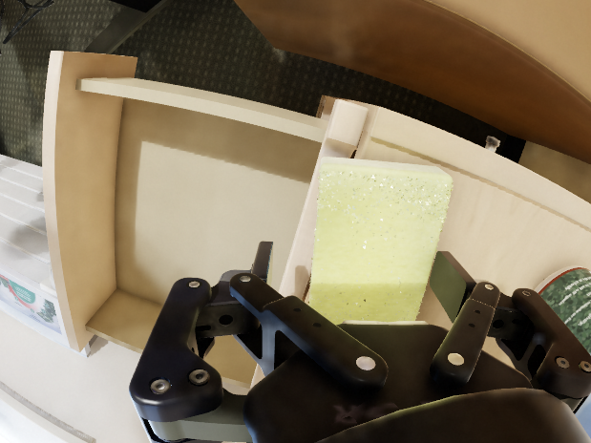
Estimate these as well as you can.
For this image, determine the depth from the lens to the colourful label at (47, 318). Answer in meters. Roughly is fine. 0.42
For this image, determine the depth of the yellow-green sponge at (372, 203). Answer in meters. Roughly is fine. 0.15
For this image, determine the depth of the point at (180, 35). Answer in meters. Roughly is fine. 0.76
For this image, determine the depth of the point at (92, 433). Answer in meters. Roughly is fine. 0.33
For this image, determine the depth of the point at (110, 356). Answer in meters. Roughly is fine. 0.48
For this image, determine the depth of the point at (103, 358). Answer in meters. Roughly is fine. 0.47
